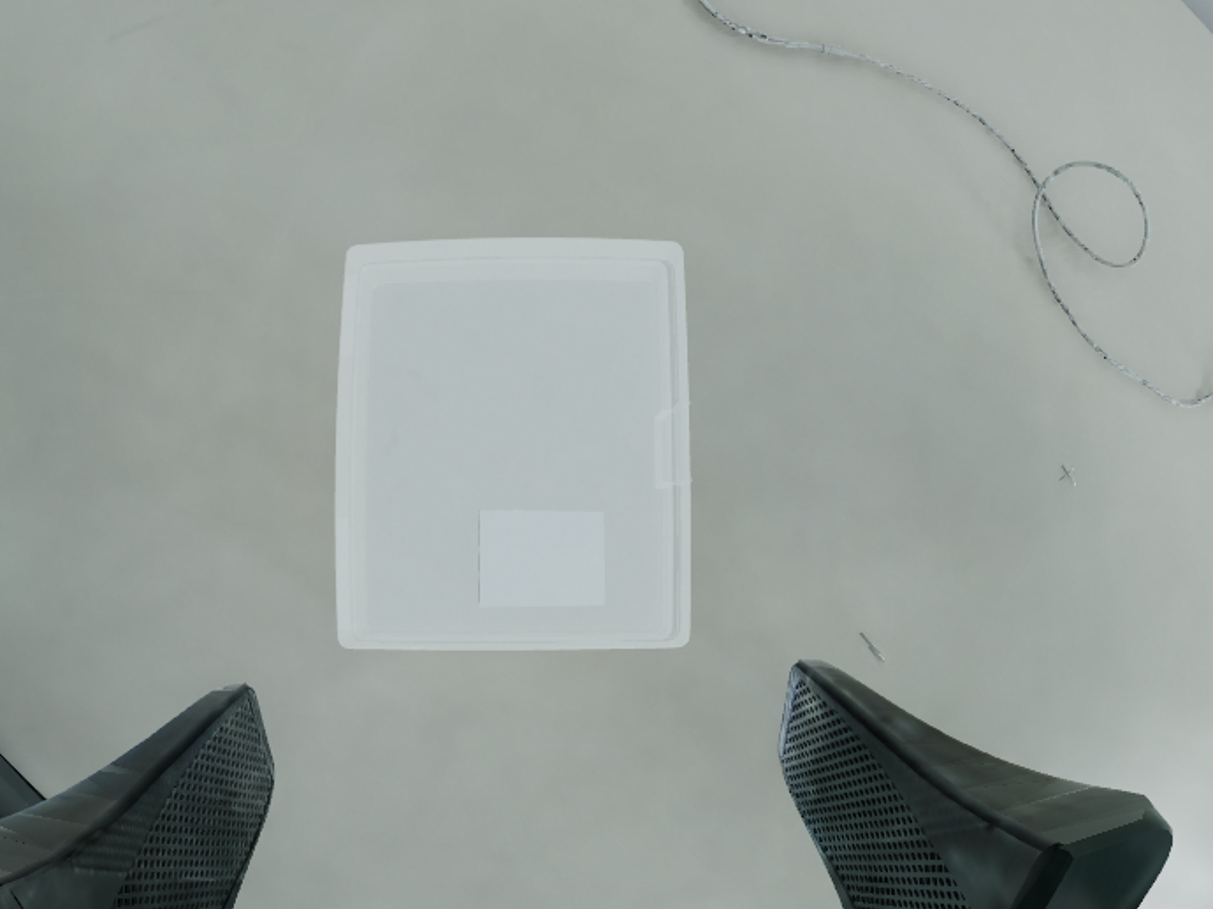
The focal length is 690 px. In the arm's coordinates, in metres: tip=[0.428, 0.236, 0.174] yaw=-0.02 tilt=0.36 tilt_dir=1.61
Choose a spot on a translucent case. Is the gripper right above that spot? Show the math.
Translucent case: pixel (508, 350)
Where the gripper would land: (528, 649)
Offset right in the image ≈ -0.002 m
Offset up in the image ≈ 0.080 m
Image right, in the arm's axes = (cos(yaw), sin(yaw)) = (cos(-0.02), sin(-0.02)) = (1.000, -0.020)
Image up, in the arm's axes = (-sin(yaw), cos(yaw)) = (0.020, 1.000)
Move = offset right × image right + offset up × image up = -0.002 × (1.000, -0.020) + 0.080 × (0.020, 1.000) = (0.000, 0.080) m
New position = tip + move = (0.428, 0.236) + (0.000, 0.080) = (0.428, 0.316) m
Length of the move = √(0.000² + 0.080²) = 0.080 m
Lined up (within 0.02 m)? 0.080 ≥ 0.02, so no
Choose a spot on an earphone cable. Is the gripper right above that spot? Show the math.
Earphone cable: pixel (1069, 166)
Where the gripper would land: (528, 649)
Offset right in the image ≈ 0.188 m
Offset up in the image ≈ 0.155 m
Image right, in the arm's axes = (cos(yaw), sin(yaw)) = (cos(-0.02), sin(-0.02)) = (1.000, -0.020)
Image up, in the arm's axes = (-sin(yaw), cos(yaw)) = (0.020, 1.000)
Move = offset right × image right + offset up × image up = 0.188 × (1.000, -0.020) + 0.155 × (0.020, 1.000) = (0.191, 0.151) m
New position = tip + move = (0.428, 0.236) + (0.191, 0.151) = (0.619, 0.387) m
Length of the move = √(0.191² + 0.151²) = 0.243 m
Lined up (within 0.02 m)? 0.243 ≥ 0.02, so no
